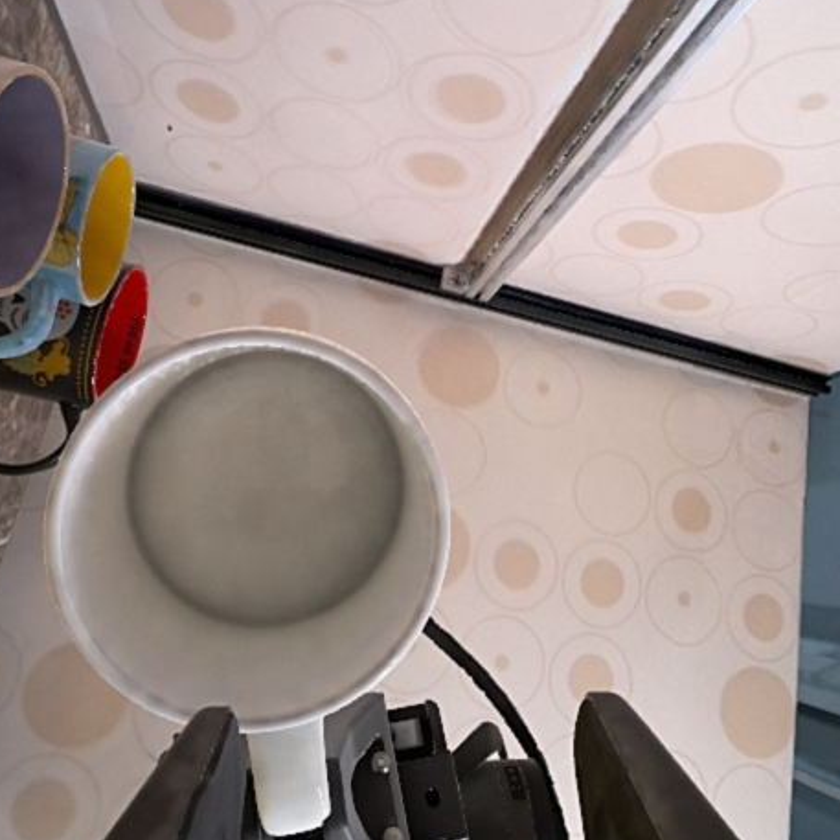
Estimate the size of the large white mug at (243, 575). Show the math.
True span ~ 7.9 cm
Edges: (128, 698), (407, 401)
Span in pixels = sqrt((407 - 128)**2 + (698 - 401)**2) = 407 px
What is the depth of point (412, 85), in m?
0.575
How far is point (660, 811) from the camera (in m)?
0.072
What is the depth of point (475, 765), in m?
0.314
